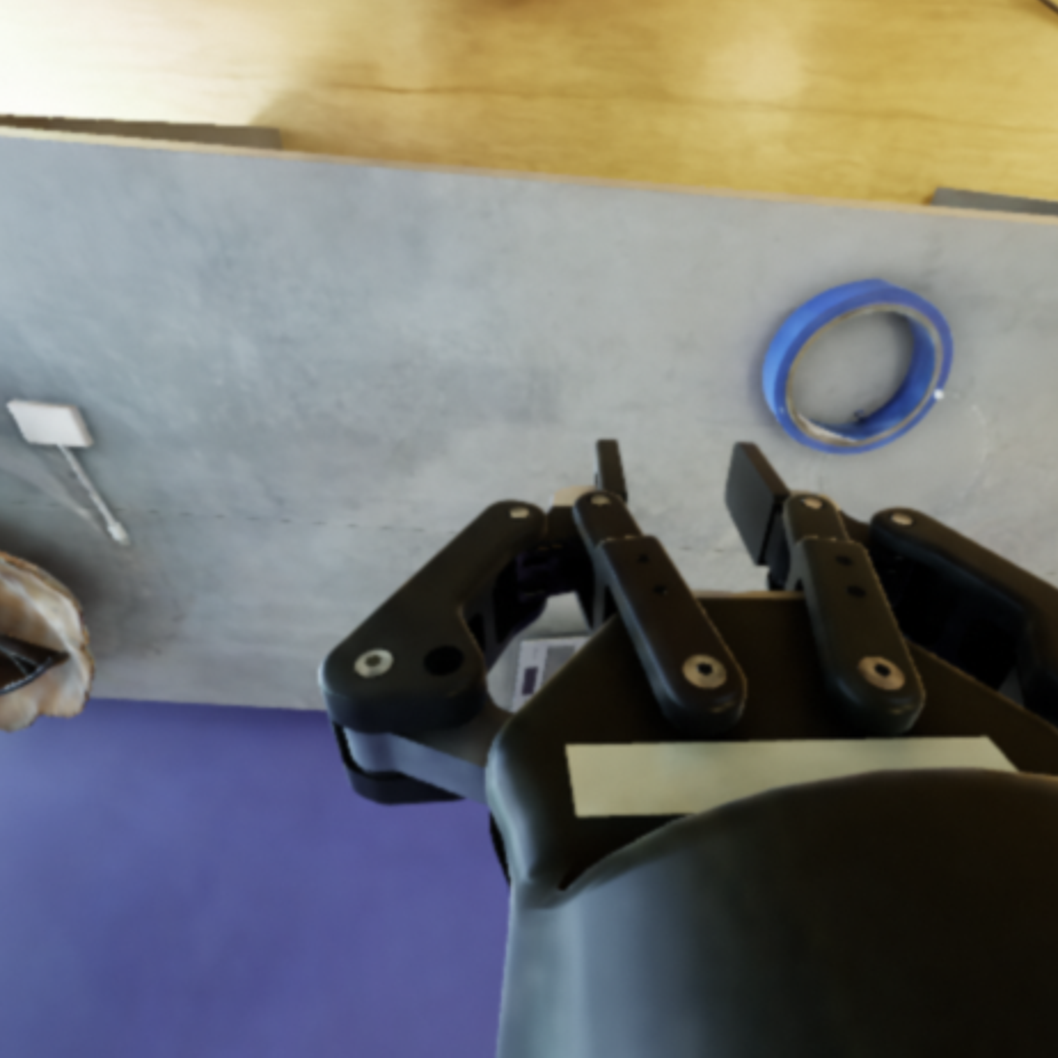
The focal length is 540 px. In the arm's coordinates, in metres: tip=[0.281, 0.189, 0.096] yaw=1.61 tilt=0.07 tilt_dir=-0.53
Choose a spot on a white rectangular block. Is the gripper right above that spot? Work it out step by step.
White rectangular block: at (62, 433)
Where the gripper would land: (644, 325)
Offset right in the picture ≈ -0.362 m
Offset up in the picture ≈ -0.085 m
Picture right, in the arm's axes = (cos(yaw), sin(yaw)) = (cos(1.61), sin(1.61)) = (-0.039, 0.999)
Picture up, in the arm's axes = (-sin(yaw), cos(yaw)) = (-0.999, -0.039)
Move = offset right × picture right + offset up × picture up = -0.362 × (-0.039, 0.999) + (-0.085) × (-0.999, -0.039) = (0.099, -0.358) m
New position = tip + move = (0.281, 0.189) + (0.099, -0.358) = (0.380, -0.169) m
Length of the move = √(0.099² + (-0.358)²) = 0.371 m
Lined up (within 0.02 m)? 0.371 ≥ 0.02, so no
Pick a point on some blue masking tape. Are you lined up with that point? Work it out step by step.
Blue masking tape: at (862, 301)
Where the gripper would land: (644, 325)
Offset right in the picture ≈ 0.107 m
Offset up in the picture ≈ 0.024 m
Picture right, in the arm's axes = (cos(yaw), sin(yaw)) = (cos(1.61), sin(1.61)) = (-0.039, 0.999)
Picture up, in the arm's axes = (-sin(yaw), cos(yaw)) = (-0.999, -0.039)
Move = offset right × picture right + offset up × picture up = 0.107 × (-0.039, 0.999) + 0.024 × (-0.999, -0.039) = (-0.028, 0.106) m
New position = tip + move = (0.281, 0.189) + (-0.028, 0.106) = (0.253, 0.295) m
Length of the move = √((-0.028)² + 0.106²) = 0.110 m
Lined up (within 0.02 m)? 0.110 ≥ 0.02, so no
